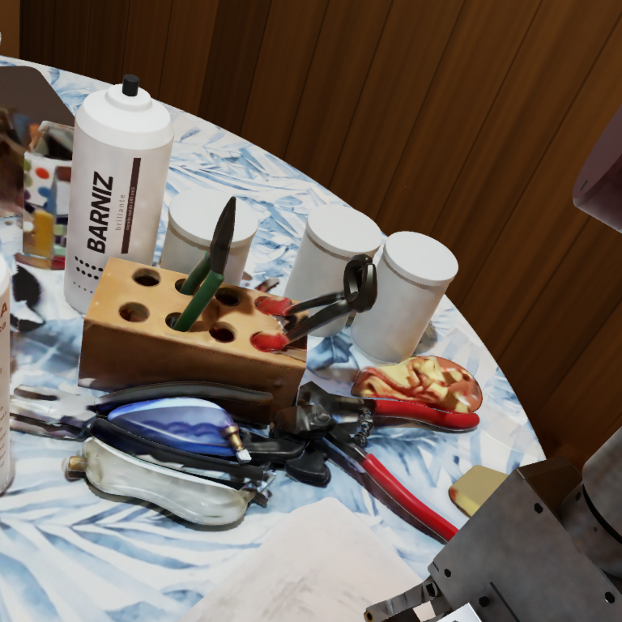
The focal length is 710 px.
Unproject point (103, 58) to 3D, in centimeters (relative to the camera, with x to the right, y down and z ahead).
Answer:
(-49.7, -60.3, 169.5)

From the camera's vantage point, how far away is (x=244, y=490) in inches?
21.17

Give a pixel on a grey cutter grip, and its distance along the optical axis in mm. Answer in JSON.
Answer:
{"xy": [189, 494], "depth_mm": 521}

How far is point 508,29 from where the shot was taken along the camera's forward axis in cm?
112.3

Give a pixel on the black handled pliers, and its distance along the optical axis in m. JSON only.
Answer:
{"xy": [72, 411], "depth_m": 0.536}

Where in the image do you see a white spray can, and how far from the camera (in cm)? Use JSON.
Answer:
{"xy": [104, 181], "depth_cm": 55.2}

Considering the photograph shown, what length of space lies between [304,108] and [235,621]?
1120mm

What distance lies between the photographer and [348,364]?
2.279 feet

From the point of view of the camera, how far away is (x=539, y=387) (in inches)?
53.26

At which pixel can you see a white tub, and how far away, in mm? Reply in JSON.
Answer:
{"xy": [419, 277], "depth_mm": 640}

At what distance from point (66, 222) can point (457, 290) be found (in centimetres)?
87.8

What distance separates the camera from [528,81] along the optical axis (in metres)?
1.137

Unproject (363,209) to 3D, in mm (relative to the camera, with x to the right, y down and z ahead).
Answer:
(105, -205, 1427)

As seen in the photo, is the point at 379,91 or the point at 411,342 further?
the point at 379,91

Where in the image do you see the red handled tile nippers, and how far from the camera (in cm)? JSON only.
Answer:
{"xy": [307, 417], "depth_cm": 57.9}

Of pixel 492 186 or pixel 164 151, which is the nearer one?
pixel 164 151

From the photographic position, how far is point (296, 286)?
2.260ft

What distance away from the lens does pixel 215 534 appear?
0.520 meters

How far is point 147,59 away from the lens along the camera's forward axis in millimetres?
1610

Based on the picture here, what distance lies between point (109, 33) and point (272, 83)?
482 millimetres

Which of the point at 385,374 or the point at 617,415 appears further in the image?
the point at 617,415

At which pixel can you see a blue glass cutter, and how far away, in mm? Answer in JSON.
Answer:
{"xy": [181, 423], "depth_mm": 547}

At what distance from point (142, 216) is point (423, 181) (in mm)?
830
